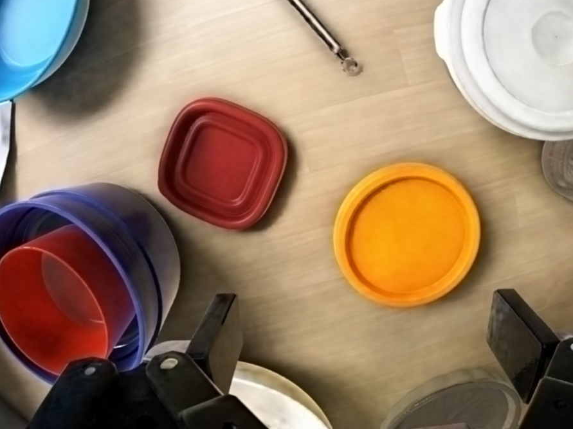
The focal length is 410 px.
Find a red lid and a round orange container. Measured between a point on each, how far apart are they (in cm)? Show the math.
Red lid: at (208, 145), depth ≈ 22.1 cm
Round orange container: at (393, 209), depth ≈ 20.9 cm
Offset across the image ≈ 10.6 cm
Depth offset = 22.1 − 20.9 = 1.2 cm
Distance = √(offset across the image² + depth offset²) = √(10.6² + 1.2²) = 10.7 cm
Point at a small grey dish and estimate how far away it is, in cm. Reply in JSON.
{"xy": [494, 403], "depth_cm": 26.2}
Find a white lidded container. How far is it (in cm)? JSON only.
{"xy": [529, 13], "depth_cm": 13.7}
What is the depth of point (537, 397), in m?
0.066
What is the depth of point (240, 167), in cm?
22.4
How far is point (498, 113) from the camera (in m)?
0.163
